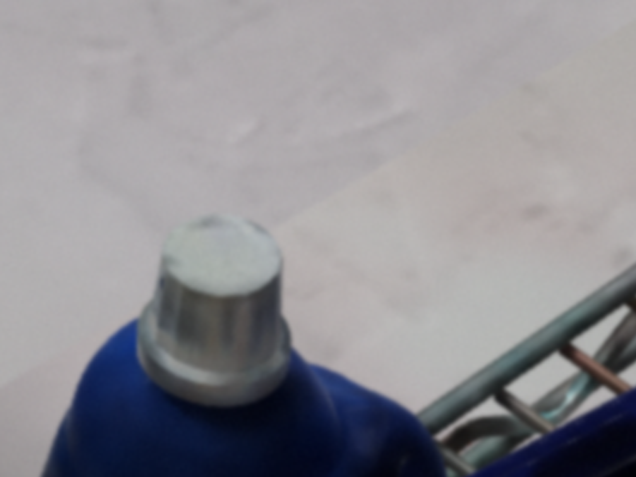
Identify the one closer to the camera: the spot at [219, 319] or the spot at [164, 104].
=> the spot at [219, 319]
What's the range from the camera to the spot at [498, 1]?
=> 6 ft
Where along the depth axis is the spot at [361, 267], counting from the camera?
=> 6 ft
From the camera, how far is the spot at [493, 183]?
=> 6 ft
